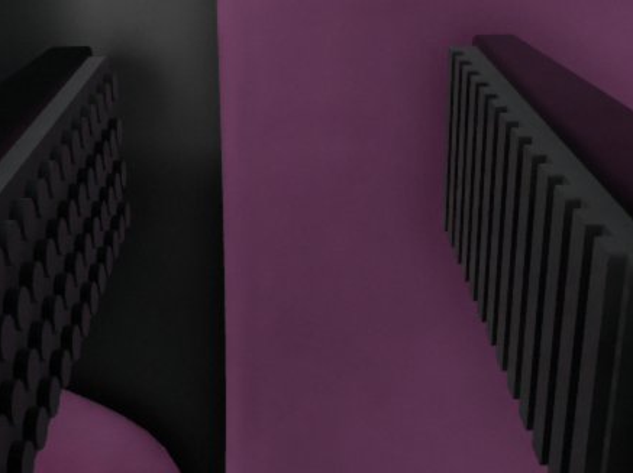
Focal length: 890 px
[request] Work out how far pixel [19, 401] is from the camera's viewpoint. Tell me briefly.
[reply] 6.2 centimeters.
[request] Do you think pixel [84, 318] or pixel [277, 78] is closer to the camera? Tell me briefly.
[reply] Pixel [84, 318] is the nearer one.
[request] Give the 3D distance separating pixel [406, 434] and pixel [186, 391]. Tell me briefly.
[reply] About 3.2 centimeters, straight-line.
